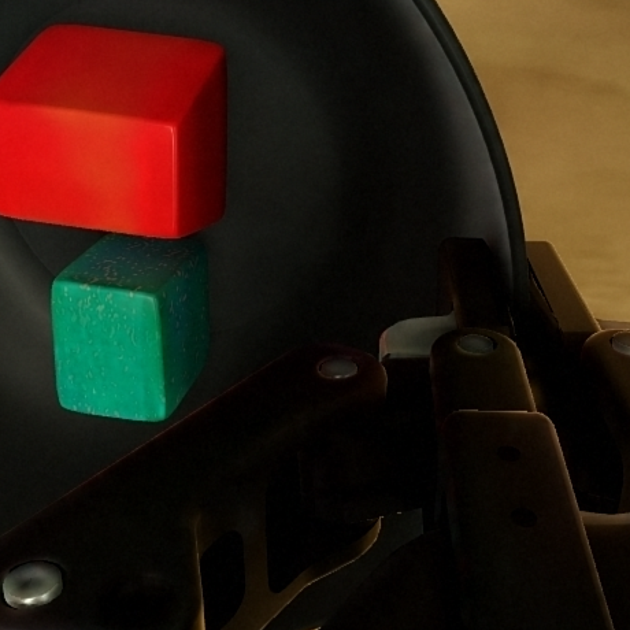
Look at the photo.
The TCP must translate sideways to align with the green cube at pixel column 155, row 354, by 6.6 centimeters to the left.
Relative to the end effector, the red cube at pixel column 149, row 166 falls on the left.
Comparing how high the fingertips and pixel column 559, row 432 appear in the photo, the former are higher.
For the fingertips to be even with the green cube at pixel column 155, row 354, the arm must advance 2.2 centimeters.
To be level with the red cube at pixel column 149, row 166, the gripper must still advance 2.1 centimeters.
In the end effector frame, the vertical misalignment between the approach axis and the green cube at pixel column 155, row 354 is 2.5 centimeters down.
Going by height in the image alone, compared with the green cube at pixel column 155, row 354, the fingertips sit higher.
